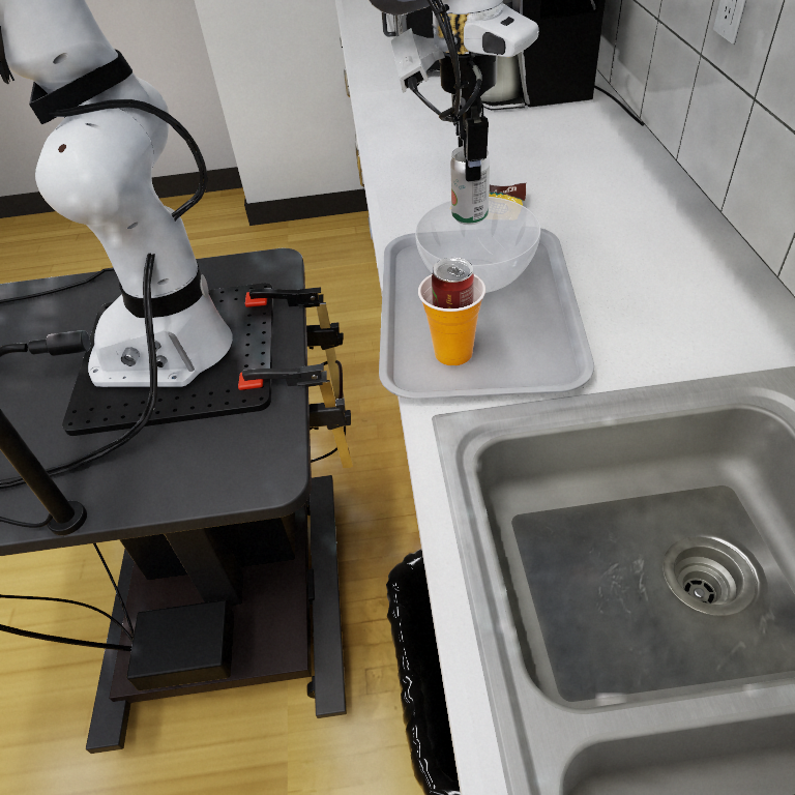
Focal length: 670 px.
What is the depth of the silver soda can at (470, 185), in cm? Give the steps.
Actual span ≈ 5.7 cm
Endpoints: (451, 185), (489, 185)
Apparent span = 489 − 451 = 38 px
Distance = focal length × actual span ÷ apparent span = 670 × 5.7 ÷ 38 = 100.5 cm
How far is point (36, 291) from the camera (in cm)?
125.2
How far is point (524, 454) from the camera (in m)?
0.918
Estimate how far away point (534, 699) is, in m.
0.659
